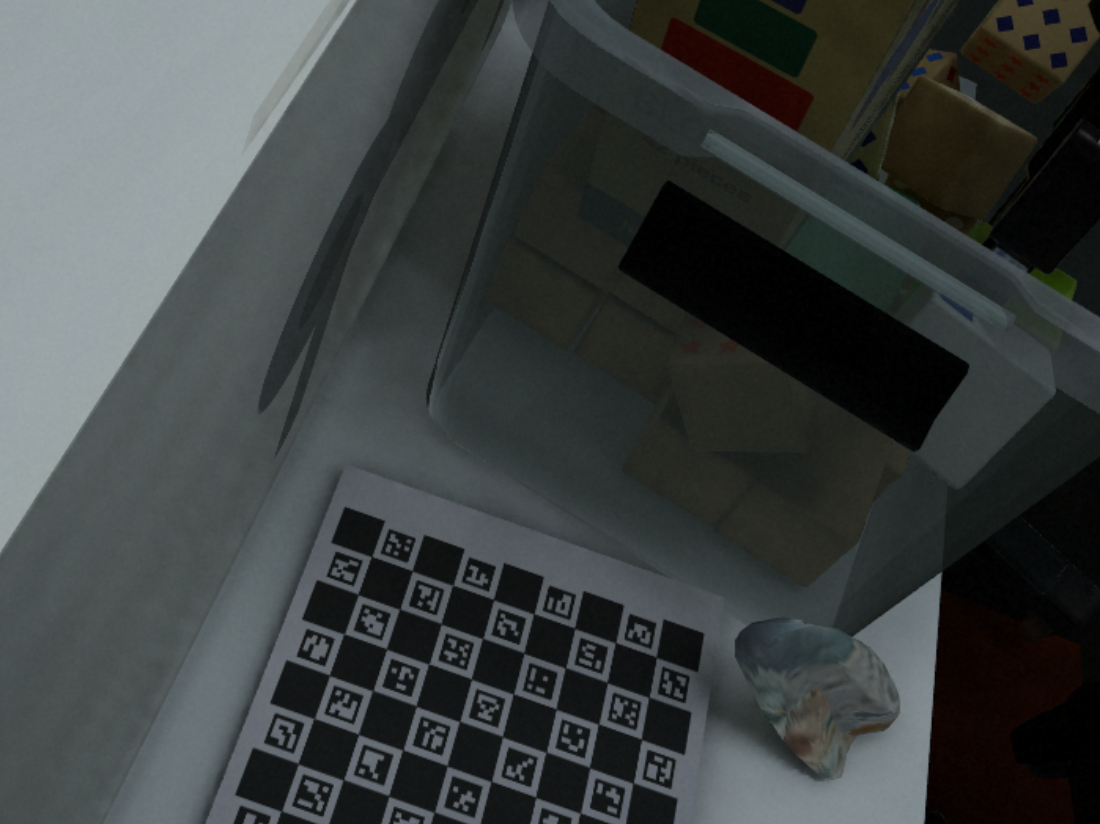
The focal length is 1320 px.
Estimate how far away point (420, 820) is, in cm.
53.2
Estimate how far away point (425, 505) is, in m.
0.620
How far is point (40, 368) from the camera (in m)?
0.188
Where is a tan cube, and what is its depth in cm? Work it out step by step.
Position in the image: (968, 136)
Opposite edges: (923, 198), (980, 103)
Span in the image = √((980 − 923)² + (198 − 103)²) = 111 px
Real span ≈ 6.3 cm
Distance = focal length × real span / span in the image = 1320 × 6.3 / 111 = 74.9 cm
